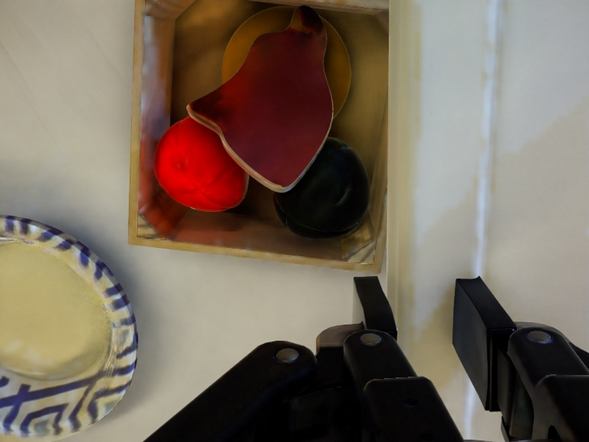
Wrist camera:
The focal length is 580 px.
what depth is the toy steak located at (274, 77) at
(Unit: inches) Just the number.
11.3

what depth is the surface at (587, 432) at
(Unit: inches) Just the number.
3.5

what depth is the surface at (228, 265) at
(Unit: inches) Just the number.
14.4

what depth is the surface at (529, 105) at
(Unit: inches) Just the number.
6.0

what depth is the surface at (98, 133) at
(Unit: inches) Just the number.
13.5

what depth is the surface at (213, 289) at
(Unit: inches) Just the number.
14.6

